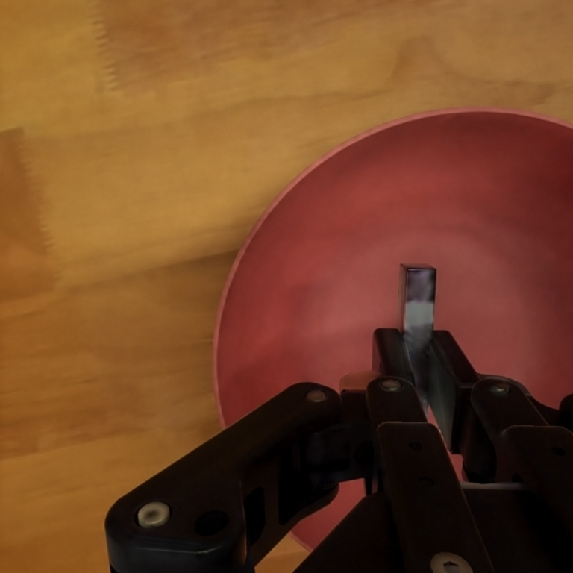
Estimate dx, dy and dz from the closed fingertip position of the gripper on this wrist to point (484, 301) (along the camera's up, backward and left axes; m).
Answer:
(0.017, -0.062, -0.049)

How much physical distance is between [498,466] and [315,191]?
11.4 cm

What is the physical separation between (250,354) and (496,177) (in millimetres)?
120

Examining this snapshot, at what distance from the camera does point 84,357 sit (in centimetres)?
24.8

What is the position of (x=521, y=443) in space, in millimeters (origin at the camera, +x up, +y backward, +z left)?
(-29, -94, -43)

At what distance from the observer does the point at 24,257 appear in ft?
0.796

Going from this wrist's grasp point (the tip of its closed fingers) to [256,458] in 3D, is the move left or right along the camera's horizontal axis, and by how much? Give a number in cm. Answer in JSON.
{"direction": "left", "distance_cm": 4.6}

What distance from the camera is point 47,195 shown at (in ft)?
0.781

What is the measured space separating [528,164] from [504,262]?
0.051 m

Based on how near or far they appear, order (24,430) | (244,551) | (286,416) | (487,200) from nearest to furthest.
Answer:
1. (244,551)
2. (286,416)
3. (487,200)
4. (24,430)

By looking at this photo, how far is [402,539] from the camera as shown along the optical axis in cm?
7.4

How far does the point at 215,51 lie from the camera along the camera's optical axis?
22.5 cm

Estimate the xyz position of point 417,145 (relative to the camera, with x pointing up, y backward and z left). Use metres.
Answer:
(0.051, -0.185, -0.047)

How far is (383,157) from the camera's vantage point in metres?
0.189

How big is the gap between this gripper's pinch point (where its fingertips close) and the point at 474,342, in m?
0.079

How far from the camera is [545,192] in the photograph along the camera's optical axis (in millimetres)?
198

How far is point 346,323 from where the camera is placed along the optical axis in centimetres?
23.4

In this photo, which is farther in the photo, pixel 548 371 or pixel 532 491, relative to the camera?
pixel 548 371

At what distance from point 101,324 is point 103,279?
22 mm

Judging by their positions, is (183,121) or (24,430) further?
(24,430)

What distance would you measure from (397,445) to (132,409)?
0.187 meters

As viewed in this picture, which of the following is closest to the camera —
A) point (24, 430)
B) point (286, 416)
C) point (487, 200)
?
point (286, 416)

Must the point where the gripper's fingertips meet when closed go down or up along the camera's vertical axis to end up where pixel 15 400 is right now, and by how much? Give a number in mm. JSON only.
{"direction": "down", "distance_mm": 33}

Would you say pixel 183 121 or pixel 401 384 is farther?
pixel 183 121

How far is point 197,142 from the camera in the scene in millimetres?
231

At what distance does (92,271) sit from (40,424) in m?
0.082

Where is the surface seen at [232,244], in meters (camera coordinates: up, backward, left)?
(0.019, -0.236, 0.025)
